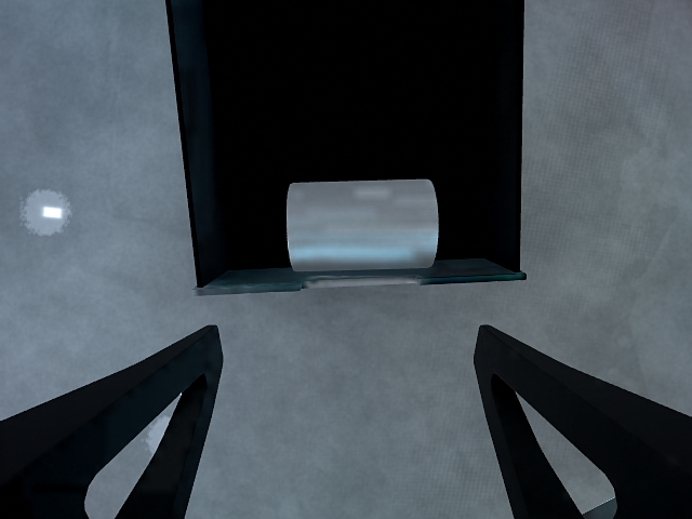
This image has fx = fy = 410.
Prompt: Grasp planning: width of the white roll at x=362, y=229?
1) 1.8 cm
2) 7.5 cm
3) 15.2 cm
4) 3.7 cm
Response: 4

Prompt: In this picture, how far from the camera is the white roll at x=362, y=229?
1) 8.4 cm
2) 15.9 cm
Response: 2

